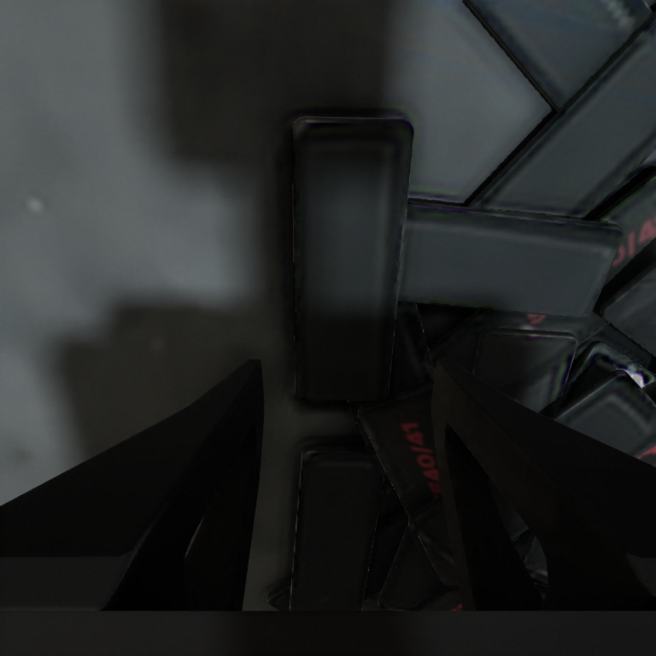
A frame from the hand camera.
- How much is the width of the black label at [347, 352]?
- 23 millimetres
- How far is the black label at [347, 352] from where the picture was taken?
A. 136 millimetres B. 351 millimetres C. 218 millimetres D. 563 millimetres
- A
